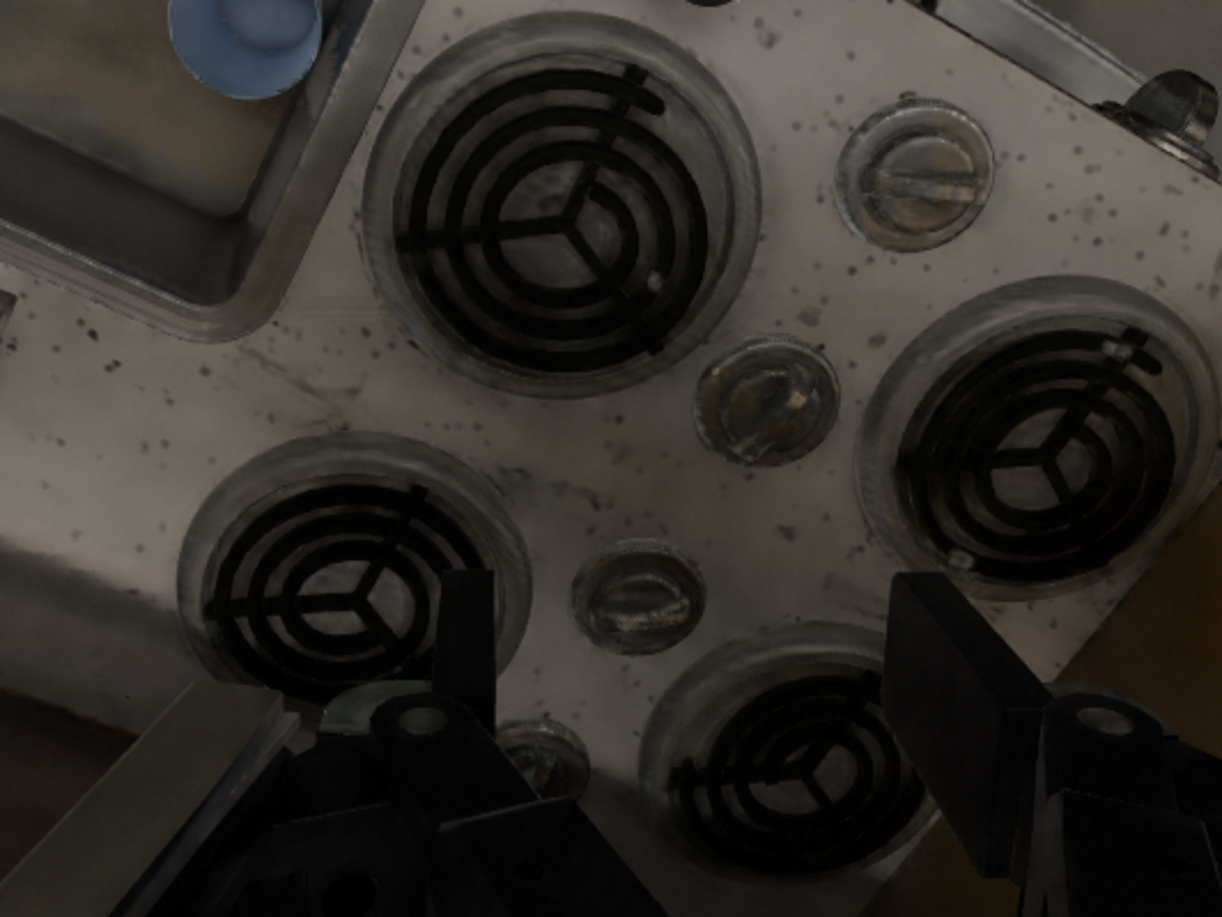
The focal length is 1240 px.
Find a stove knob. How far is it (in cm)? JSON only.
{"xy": [761, 421], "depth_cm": 44.3}
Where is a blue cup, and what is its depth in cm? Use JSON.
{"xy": [244, 14], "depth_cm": 45.3}
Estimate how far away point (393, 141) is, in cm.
39.9
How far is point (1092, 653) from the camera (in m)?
0.506
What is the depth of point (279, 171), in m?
0.443
